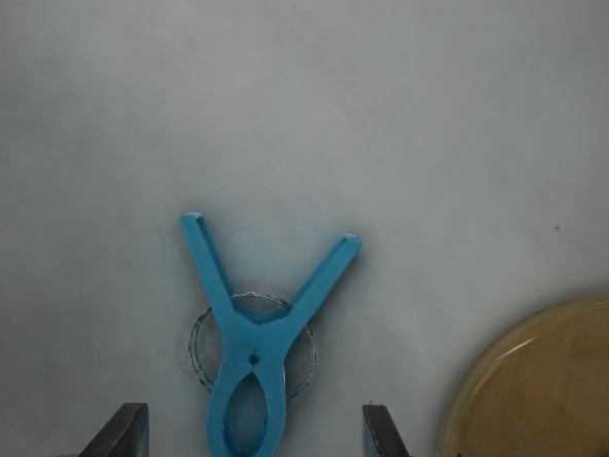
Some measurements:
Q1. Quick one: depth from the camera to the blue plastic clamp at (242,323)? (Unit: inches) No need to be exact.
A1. 9

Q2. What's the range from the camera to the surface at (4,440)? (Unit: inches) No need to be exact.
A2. 10

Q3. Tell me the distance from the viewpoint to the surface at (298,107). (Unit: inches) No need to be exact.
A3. 10

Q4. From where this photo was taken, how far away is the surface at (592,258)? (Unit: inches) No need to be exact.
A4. 10

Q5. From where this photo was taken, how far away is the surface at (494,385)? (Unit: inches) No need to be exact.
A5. 9

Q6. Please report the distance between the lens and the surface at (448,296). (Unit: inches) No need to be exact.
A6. 10

